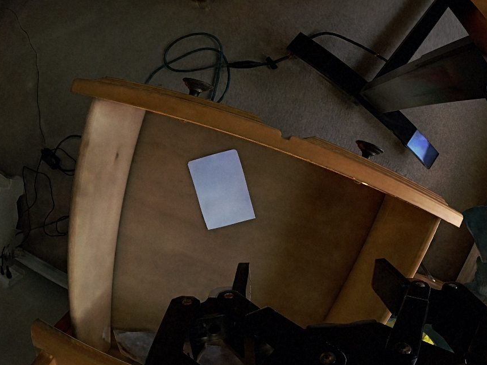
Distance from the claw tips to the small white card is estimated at 16.7 centimetres.
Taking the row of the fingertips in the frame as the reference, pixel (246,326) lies below it.
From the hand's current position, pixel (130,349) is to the left.
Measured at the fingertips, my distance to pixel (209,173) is 17.9 centimetres.
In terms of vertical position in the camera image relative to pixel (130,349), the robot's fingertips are further up.
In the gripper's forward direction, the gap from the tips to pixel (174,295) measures 14.6 centimetres.
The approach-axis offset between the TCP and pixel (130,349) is 11.8 centimetres.
